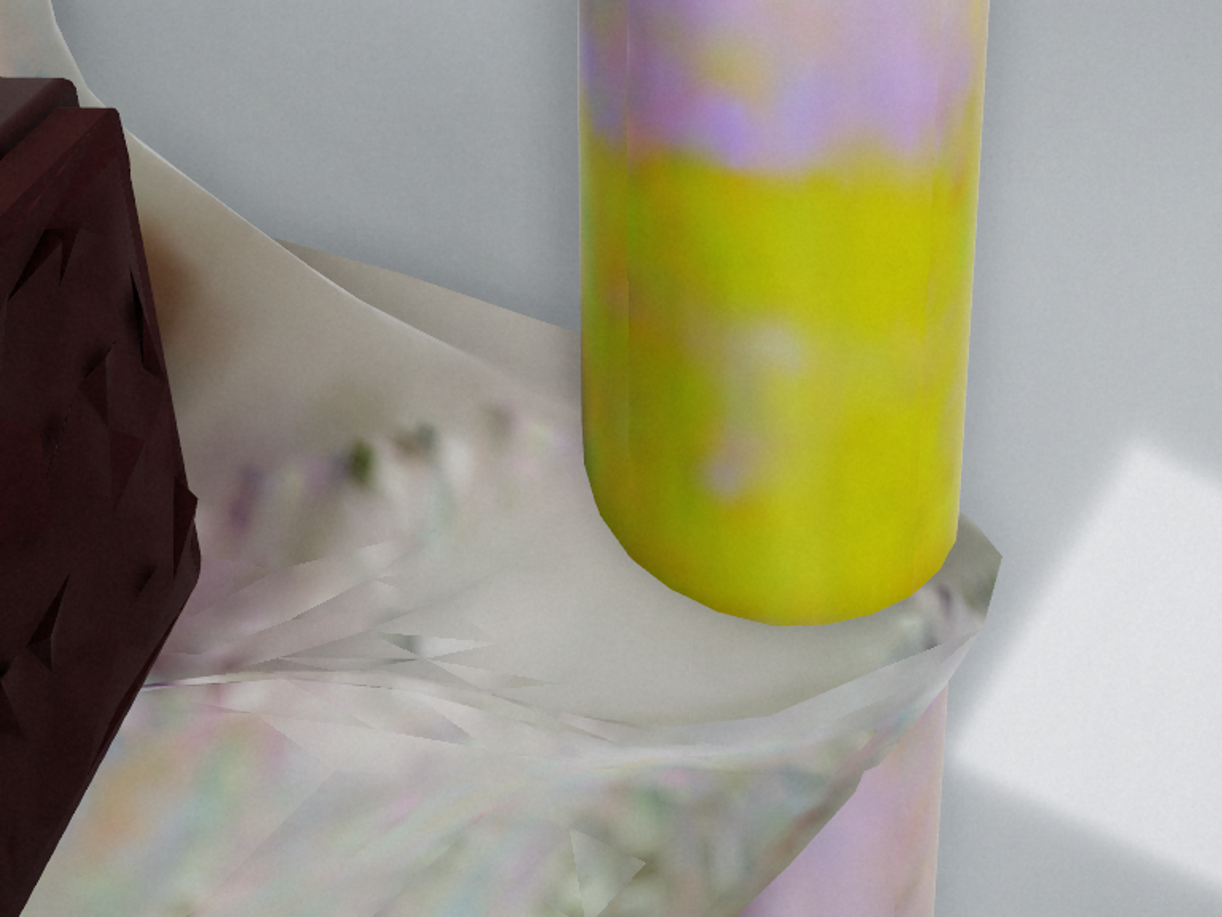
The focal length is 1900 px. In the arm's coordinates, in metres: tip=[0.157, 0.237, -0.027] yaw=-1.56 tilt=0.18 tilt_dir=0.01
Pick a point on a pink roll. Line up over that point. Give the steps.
Pink roll: at (718, 268)
Going straight down, the gripper lands at: (831, 122)
Gap right in the picture ≈ -0.008 m
Gap up in the picture ≈ -0.010 m
Picture right, in the arm's axes = (cos(yaw), sin(yaw)) = (cos(-1.56), sin(-1.56)) = (0.011, -1.000)
Picture up, in the arm's axes = (-sin(yaw), cos(yaw)) = (1.000, 0.011)
Move = gap right × picture right + gap up × picture up = -0.008 × (0.011, -1.000) + (-0.010) × (1.000, 0.011) = (-0.010, 0.008) m
Goal = tip + move = (0.157, 0.237) + (-0.010, 0.008) = (0.147, 0.245) m
Distance to move = √((-0.010)² + 0.008²) = 0.013 m
Already lined up (within 0.02 m)? 0.013 < 0.02, so yes
